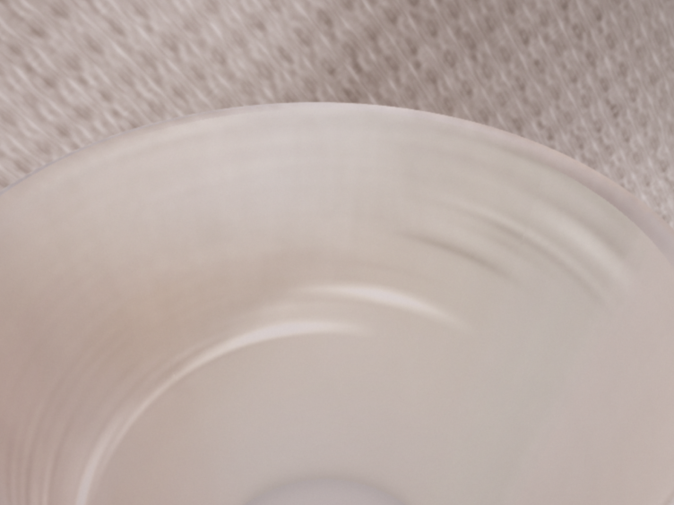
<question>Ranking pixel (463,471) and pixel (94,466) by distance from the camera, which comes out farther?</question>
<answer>Pixel (463,471).</answer>
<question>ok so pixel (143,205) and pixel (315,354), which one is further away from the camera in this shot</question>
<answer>Pixel (315,354).</answer>
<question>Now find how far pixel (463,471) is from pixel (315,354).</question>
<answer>33 mm.</answer>
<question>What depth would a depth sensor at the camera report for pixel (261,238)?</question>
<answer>91 mm.</answer>
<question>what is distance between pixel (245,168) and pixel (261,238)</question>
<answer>12 mm.</answer>
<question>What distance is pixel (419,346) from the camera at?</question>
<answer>99 mm.</answer>
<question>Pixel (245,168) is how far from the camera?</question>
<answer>85 mm.</answer>
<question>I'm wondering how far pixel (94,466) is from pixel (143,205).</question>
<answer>36 mm.</answer>
